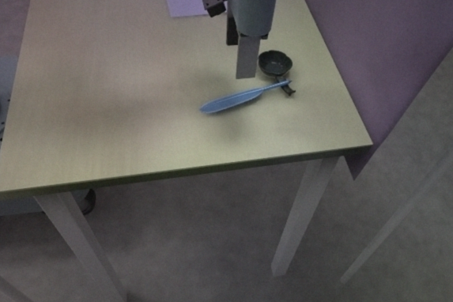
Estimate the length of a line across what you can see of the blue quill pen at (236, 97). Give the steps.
Physical size: about 17.7 cm
Edge pixels: (200, 110), (290, 80)
Apparent size = sqrt((290 - 200)^2 + (110 - 80)^2) = 95 px
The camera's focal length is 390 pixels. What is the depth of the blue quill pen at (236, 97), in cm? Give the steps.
Depth = focal length * physical size / apparent size = 390 * 17.7 / 95 = 72.7 cm
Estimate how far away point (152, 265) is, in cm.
126.1
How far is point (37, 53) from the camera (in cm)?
73.2
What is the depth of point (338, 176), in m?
1.528
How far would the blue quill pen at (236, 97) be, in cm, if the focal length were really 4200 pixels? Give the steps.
Depth = focal length * physical size / apparent size = 4200 * 17.7 / 95 = 782.5 cm
